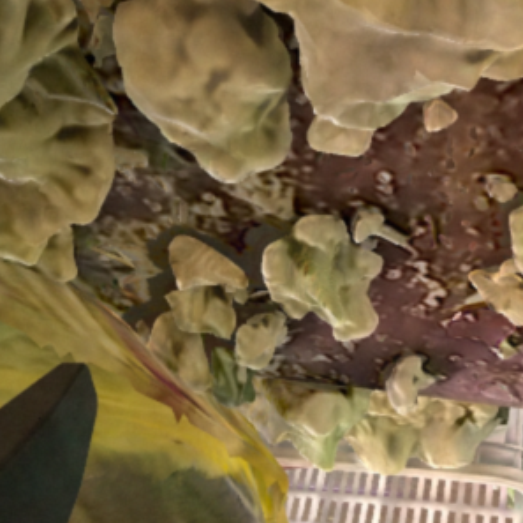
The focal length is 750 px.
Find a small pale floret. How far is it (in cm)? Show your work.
Pixel: (342, 298)
Opposite edges: (283, 237), (376, 326)
Apparent size = √((376 - 283)² + (326 - 237)²) = 129 px
True size ≈ 6.5 cm
Distance from the camera = focal length · true size / apparent size = 750 · 6.5 / 129 = 37.8 cm
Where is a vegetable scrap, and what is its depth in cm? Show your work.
Pixel: (219, 321)
Opposite edges: (172, 314), (233, 310)
Apparent size = √((233 - 172)² + (314 - 310)²) = 61 px
True size ≈ 3.3 cm
Distance from the camera = focal length · true size / apparent size = 750 · 3.3 / 61 = 40.6 cm
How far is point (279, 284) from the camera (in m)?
0.35
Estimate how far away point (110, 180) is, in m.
0.33
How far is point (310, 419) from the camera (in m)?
0.45
